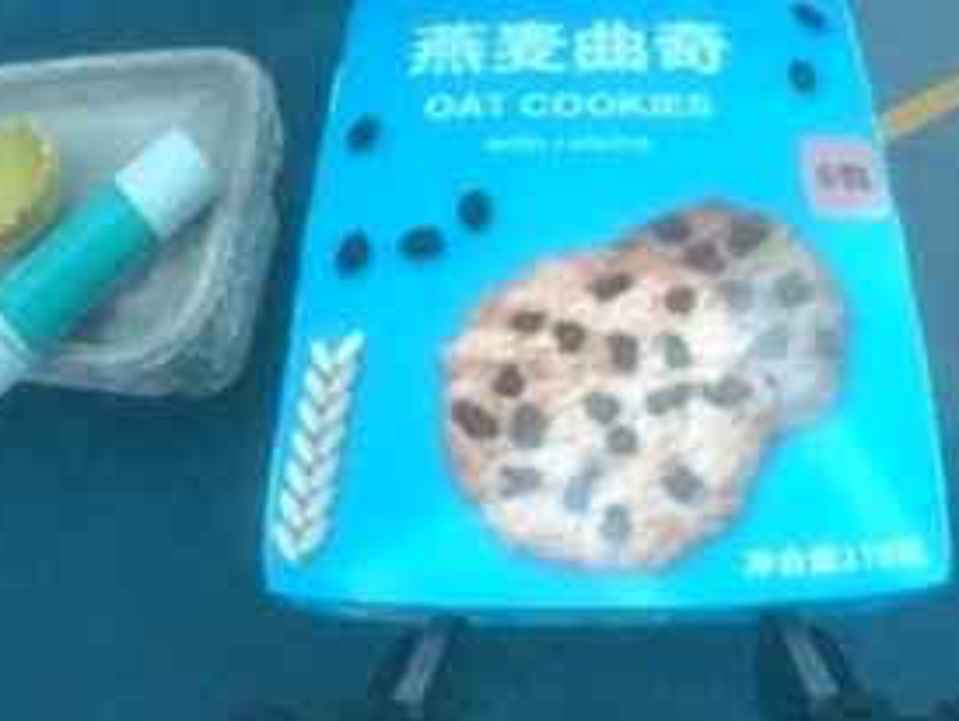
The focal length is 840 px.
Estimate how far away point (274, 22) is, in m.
0.372
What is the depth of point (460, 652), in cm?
15.5
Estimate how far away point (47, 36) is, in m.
0.376
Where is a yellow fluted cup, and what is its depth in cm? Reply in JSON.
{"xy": [19, 162], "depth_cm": 22.7}
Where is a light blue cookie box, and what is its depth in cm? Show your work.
Position in the image: (631, 264)
Edges: (297, 304), (912, 304)
Size in the image = 912 − 297 = 615 px
Physical size ≈ 13.1 cm
Distance from the camera = focal length × physical size ÷ size in the image = 840 × 13.1 ÷ 615 = 17.9 cm
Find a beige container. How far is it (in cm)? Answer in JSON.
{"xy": [239, 295], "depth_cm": 24.4}
